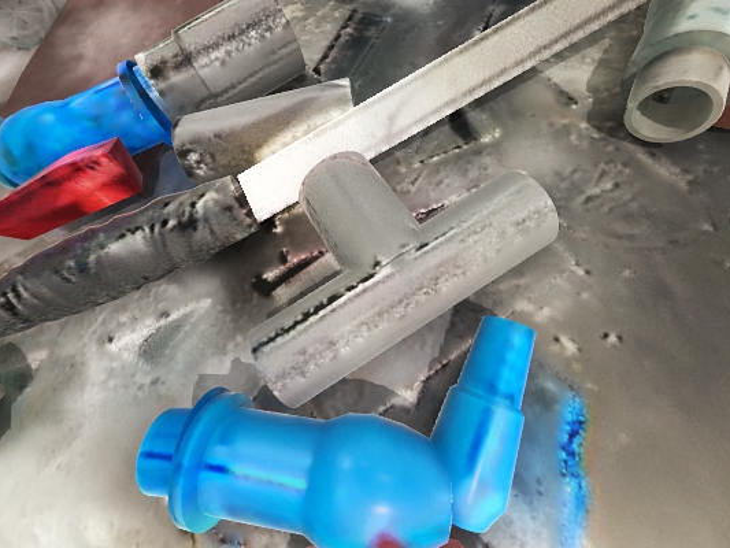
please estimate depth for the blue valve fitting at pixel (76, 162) Relative to the camera, the blue valve fitting at pixel (76, 162) sits at a depth of 11.3cm.
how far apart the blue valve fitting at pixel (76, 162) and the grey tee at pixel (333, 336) The real-world distance between the blue valve fitting at pixel (76, 162) and the grey tee at pixel (333, 336) is approximately 10.3cm.
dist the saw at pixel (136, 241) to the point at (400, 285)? Measured point to point, the saw at pixel (136, 241) and the point at (400, 285) are 8.9cm apart.
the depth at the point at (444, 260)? Along the camera's viewing axis, the point at (444, 260) is 8.6cm out.
